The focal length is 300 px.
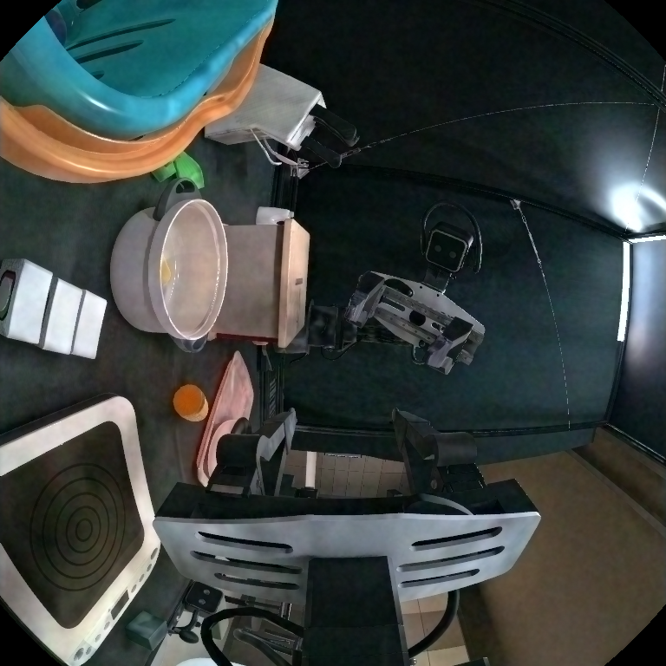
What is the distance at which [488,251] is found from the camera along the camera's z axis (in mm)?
751

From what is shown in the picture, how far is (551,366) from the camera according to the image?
806 millimetres

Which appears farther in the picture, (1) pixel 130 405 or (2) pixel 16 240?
(1) pixel 130 405

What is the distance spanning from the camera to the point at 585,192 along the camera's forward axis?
0.553 metres

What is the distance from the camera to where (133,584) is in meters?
0.137

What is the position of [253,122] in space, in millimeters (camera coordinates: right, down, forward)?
(-84, -223, 251)

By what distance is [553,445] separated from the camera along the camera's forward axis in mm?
859

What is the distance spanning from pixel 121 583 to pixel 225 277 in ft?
0.939

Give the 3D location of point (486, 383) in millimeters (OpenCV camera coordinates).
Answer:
(472, 156, 815)

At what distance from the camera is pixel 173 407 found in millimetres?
282

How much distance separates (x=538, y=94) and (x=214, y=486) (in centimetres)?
61.7

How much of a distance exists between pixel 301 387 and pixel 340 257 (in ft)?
1.296

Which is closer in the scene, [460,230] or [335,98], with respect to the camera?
[460,230]

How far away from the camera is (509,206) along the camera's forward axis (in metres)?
0.735

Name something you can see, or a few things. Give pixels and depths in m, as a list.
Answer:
- dark green block (162,622): 0.153 m
- round container (191,312): 0.259 m
- white block (89,300): 0.127 m

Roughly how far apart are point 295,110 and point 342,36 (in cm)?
18.6

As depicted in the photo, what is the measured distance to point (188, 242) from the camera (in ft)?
0.848

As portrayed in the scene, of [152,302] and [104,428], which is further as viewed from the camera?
[152,302]
